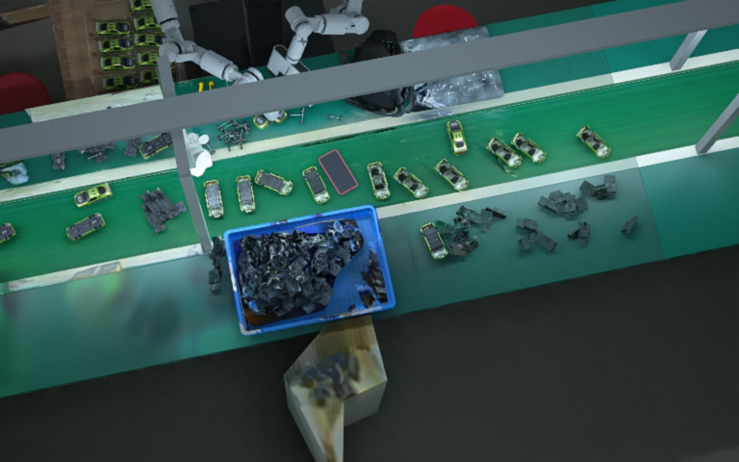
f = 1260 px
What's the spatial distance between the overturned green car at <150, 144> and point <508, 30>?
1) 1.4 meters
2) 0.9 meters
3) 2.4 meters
1

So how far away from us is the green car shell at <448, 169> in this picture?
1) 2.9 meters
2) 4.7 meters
2

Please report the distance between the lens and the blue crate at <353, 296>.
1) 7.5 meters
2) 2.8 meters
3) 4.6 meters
3

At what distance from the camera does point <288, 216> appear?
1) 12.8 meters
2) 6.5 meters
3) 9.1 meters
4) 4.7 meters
4

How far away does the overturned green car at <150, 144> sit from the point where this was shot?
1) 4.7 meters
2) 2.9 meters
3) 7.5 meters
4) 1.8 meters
1

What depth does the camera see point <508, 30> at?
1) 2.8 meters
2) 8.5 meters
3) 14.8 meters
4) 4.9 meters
4

